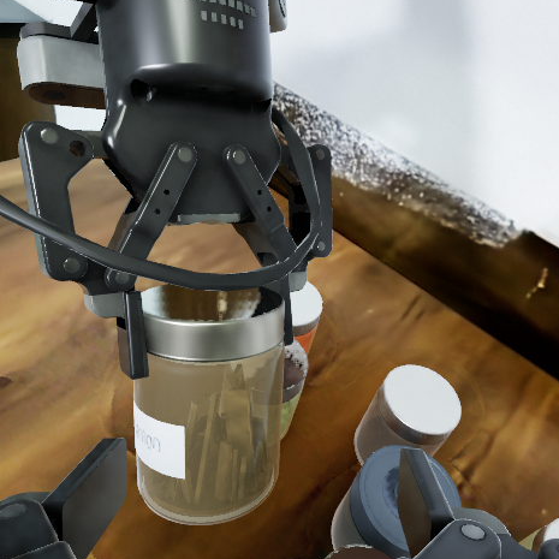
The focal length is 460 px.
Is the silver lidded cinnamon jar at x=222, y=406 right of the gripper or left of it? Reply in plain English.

Horizontally, the silver lidded cinnamon jar at x=222, y=406 is offset from the gripper to the left.

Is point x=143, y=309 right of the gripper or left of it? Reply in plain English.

To line up with point x=143, y=309, the gripper must shift left.

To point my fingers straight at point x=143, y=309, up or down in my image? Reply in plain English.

To point straight at point x=143, y=309, the robot's hand shifts in its camera picture up.

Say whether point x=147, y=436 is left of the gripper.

Yes.

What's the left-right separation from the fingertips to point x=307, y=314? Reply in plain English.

The lateral offset of point x=307, y=314 from the gripper fingertips is 11 millimeters right.

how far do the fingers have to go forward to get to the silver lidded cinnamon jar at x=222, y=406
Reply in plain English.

The fingertips would draw level with the silver lidded cinnamon jar at x=222, y=406 after a forward move of 36 millimeters.

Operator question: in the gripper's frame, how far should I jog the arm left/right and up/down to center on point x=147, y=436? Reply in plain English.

The in-plane displacement from the gripper axis to point x=147, y=436 amounts to 58 millimeters left and 16 millimeters down.

